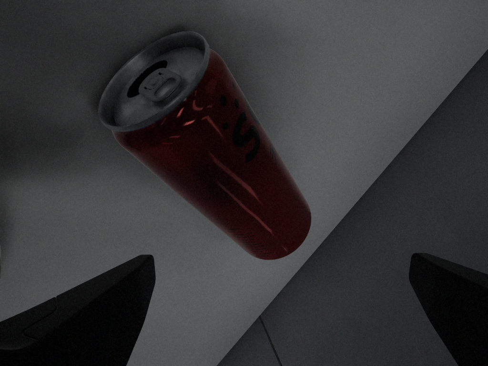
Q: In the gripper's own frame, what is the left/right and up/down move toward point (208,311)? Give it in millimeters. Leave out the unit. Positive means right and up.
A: -53, -174
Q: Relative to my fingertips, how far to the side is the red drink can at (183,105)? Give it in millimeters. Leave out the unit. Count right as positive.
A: -35
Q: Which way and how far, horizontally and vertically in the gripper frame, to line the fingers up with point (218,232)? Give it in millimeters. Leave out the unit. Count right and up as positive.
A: -35, -53
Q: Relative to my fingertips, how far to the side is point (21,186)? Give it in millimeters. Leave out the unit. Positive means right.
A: -132
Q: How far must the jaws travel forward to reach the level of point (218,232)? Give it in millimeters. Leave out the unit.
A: 149
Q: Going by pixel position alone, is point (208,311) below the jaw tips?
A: yes
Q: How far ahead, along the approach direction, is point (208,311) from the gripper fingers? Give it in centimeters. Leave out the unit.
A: 20.8
